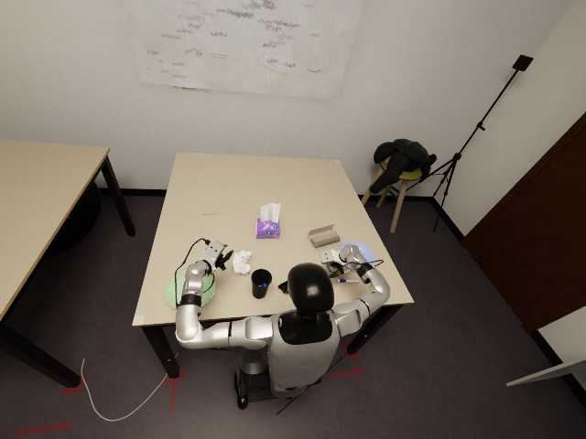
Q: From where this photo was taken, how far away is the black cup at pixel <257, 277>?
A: 1.10 meters
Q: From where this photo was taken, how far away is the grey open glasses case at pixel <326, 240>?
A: 1.36 meters
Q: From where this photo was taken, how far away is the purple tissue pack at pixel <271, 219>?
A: 1.34 meters
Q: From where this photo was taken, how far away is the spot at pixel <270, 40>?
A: 1.74 meters
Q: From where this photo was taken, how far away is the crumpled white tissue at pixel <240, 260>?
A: 1.17 meters
